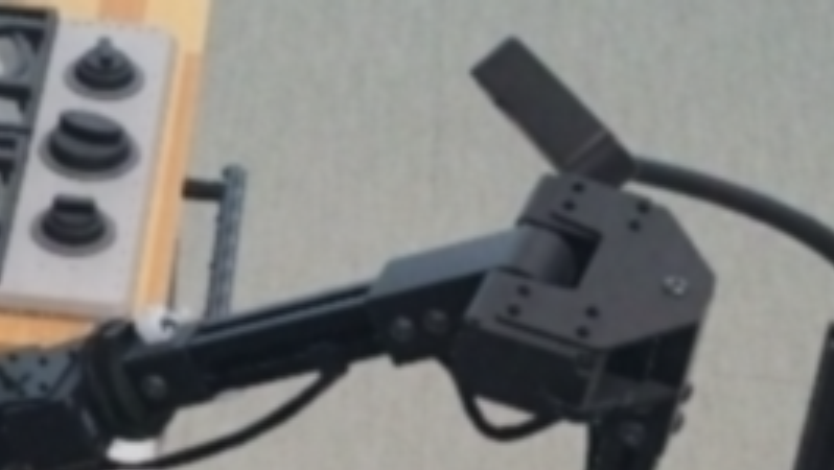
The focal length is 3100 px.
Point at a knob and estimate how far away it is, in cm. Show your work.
Pixel: (92, 142)
Endpoints: (50, 141), (128, 141)
Size in the image = 128 - 50 = 78 px
True size ~ 4.5 cm
Depth = focal length * true size / size in the image = 3100 * 4.5 / 78 = 178.8 cm
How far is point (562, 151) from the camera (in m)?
1.203
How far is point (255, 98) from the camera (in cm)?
281.9
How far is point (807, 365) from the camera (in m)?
2.569
